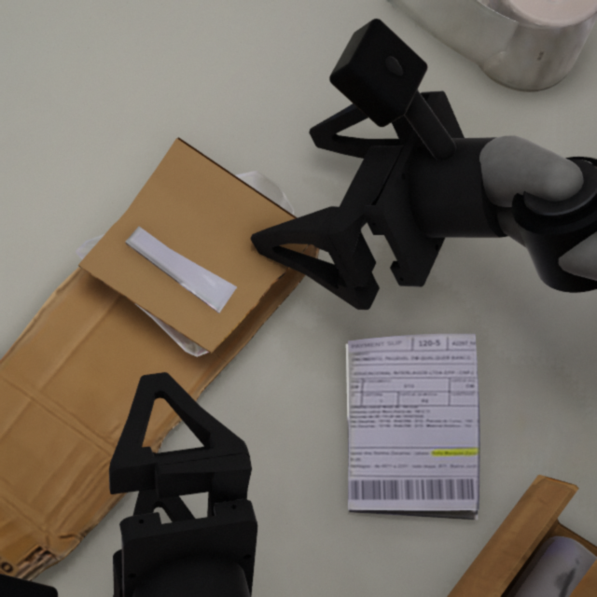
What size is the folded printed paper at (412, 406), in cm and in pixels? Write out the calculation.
Actual size ≈ 10.9 cm
Endpoints: (412, 334), (414, 515)
Size in the image = √((414 − 412)² + (515 − 334)²) = 181 px
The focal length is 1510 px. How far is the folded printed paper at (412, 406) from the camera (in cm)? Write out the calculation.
Depth = focal length × actual size / size in the image = 1510 × 10.9 / 181 = 90.9 cm
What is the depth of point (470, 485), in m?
0.894
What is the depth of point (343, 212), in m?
0.834
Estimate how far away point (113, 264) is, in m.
0.902
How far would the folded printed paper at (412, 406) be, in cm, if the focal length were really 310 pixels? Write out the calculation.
Depth = focal length × actual size / size in the image = 310 × 10.9 / 181 = 18.7 cm
